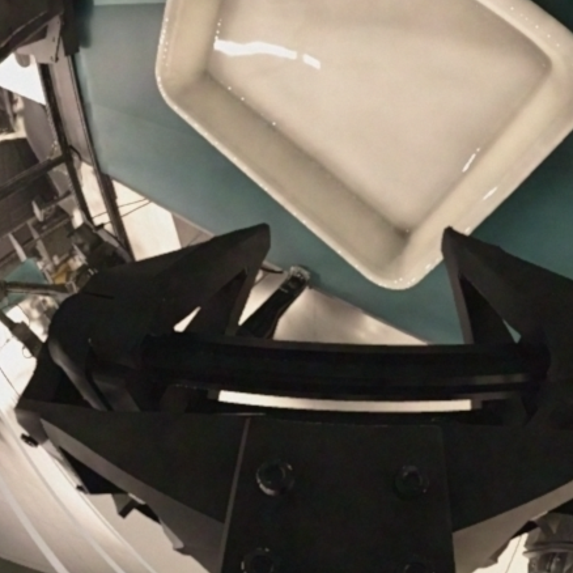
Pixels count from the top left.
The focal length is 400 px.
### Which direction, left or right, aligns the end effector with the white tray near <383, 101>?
right

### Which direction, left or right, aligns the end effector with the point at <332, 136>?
left

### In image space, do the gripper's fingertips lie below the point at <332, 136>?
yes

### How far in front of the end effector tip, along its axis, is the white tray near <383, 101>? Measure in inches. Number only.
6

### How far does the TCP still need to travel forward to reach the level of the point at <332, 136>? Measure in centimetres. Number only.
16

